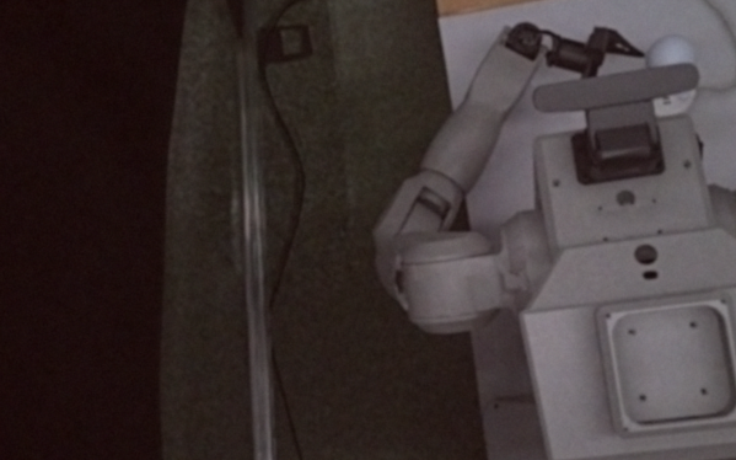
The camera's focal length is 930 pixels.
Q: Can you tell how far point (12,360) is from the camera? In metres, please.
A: 1.52 metres
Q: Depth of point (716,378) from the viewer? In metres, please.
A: 0.92 metres
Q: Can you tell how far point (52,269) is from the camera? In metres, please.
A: 1.68 metres
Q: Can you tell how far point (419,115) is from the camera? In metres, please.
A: 2.49 metres
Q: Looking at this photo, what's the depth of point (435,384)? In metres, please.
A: 2.31 metres
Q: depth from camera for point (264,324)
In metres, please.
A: 2.38 metres
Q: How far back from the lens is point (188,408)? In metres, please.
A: 2.41 metres
